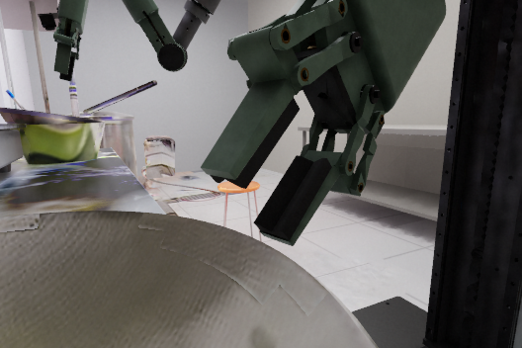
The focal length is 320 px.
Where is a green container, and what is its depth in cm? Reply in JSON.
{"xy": [52, 141], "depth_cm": 81.8}
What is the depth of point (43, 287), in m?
0.160
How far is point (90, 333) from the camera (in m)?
0.140
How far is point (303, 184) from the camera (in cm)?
17.5
